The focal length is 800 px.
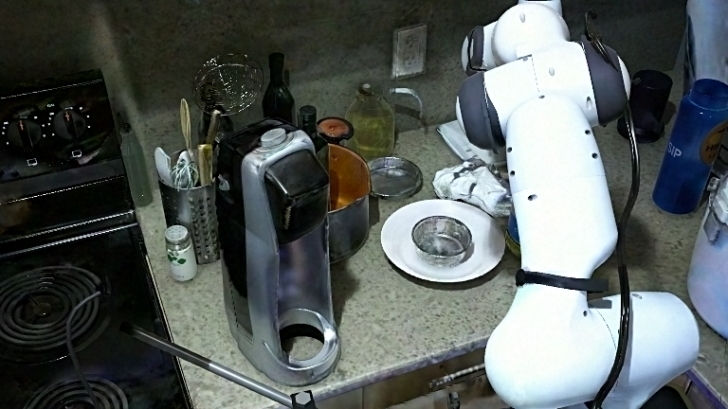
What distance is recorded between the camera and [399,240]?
1.526 m

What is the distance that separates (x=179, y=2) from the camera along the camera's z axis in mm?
1435

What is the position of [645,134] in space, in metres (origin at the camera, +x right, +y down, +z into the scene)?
(0.626, -0.155, 1.782)

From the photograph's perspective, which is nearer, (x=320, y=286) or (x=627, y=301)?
(x=627, y=301)

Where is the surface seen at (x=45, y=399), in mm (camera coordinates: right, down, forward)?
(-472, 288, 1186)

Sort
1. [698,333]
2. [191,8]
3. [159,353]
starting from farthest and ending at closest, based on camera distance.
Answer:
1. [191,8]
2. [159,353]
3. [698,333]

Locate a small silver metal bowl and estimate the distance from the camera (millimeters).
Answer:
[441,247], 1516 millimeters

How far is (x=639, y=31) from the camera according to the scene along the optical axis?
1.932 m

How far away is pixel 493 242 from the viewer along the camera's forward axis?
150.1 cm

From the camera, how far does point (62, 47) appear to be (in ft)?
4.591

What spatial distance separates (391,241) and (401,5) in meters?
0.490

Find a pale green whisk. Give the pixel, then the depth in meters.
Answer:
(192, 186), 1.394 meters

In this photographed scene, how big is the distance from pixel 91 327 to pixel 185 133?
36.3cm

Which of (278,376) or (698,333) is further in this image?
(278,376)

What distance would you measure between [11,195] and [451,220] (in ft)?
2.634

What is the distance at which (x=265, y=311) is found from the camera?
118.8 centimetres

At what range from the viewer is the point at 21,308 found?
4.423 feet

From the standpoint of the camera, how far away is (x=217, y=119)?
120.6 cm

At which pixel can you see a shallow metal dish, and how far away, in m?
(404, 177), 1.692 m

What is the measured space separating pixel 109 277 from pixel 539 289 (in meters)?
0.824

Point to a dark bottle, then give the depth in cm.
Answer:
(280,96), 156.4 cm

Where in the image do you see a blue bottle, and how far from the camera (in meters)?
(708,111), 1.456 meters
